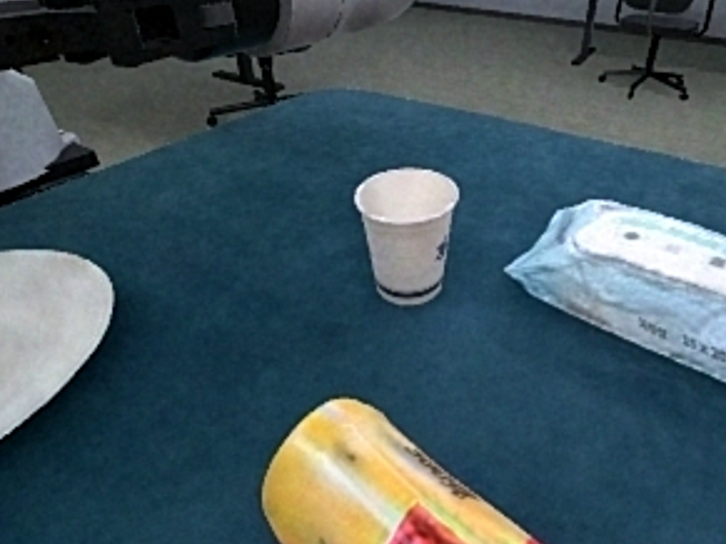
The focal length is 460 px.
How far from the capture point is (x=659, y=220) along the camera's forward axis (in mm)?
318

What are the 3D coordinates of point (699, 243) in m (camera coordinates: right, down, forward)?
(0.256, -0.023, 0.293)

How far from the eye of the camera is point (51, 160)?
0.568 meters

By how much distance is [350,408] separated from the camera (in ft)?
0.778

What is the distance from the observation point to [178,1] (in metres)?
0.188

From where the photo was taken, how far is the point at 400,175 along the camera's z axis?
14.00 inches

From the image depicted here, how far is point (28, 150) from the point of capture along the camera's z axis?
1.787ft

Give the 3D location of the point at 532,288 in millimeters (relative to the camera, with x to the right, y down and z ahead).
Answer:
(142, 6, 344)

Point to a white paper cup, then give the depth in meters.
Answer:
(407, 200), 0.368 meters

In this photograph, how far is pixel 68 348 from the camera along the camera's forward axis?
14.09 inches

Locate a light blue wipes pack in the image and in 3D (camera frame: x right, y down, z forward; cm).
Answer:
(659, 303), at (20.9, 1.7, 28.4)

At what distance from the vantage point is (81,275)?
40.5 centimetres

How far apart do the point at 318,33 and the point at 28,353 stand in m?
0.278

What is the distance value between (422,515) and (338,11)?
0.933ft
